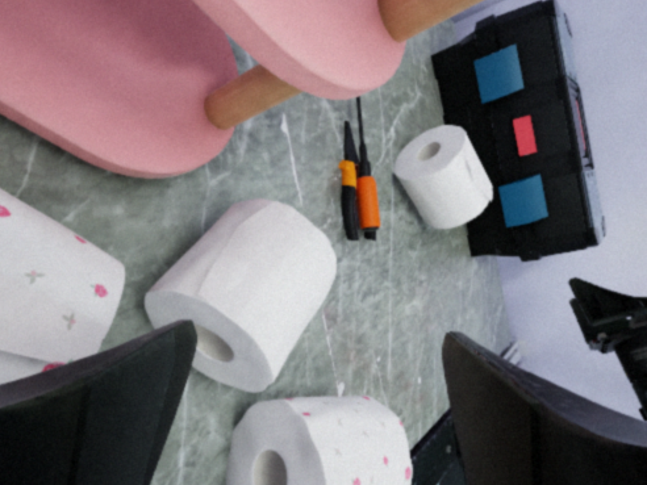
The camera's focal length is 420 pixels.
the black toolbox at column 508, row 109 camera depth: 69.5 centimetres
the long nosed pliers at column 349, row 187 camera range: 50.1 centimetres
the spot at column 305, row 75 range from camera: 18.3 centimetres
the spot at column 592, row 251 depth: 85.6 centimetres
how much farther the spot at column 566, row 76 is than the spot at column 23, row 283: 48.8 centimetres
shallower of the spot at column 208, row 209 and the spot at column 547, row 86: the spot at column 208, row 209
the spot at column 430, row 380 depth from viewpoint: 60.5 centimetres
